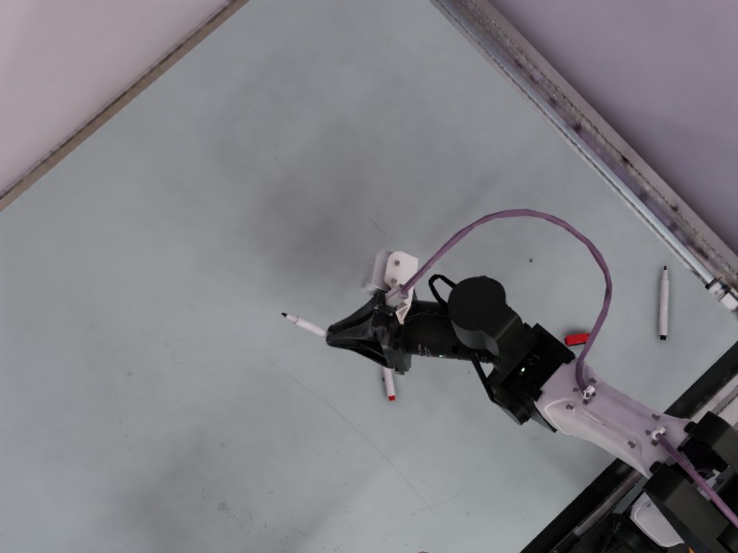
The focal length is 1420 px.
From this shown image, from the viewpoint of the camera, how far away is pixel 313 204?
5.518ft

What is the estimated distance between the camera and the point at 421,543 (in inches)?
63.86

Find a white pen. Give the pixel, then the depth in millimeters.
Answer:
(664, 301), 1671 millimeters

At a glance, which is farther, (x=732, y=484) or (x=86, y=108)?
(x=86, y=108)

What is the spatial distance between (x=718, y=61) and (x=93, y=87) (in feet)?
2.296

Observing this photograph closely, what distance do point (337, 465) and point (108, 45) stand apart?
21.24 inches

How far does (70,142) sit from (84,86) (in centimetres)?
11.5

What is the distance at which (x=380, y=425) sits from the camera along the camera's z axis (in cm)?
164.2

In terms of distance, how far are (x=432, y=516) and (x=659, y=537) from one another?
283 millimetres

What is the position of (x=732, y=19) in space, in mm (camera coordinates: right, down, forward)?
(339, -240, 1322)

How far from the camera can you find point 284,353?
1.651 m

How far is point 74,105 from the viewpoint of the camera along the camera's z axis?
1628mm

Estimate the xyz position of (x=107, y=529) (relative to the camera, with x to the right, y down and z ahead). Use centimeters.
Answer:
(-29.8, 28.8, 161.0)

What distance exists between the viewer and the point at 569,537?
63.98 inches

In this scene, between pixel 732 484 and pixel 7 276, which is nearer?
pixel 732 484

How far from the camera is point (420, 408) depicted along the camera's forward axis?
1647 millimetres

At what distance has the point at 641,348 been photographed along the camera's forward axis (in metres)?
1.670

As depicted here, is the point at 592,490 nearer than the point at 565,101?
Yes
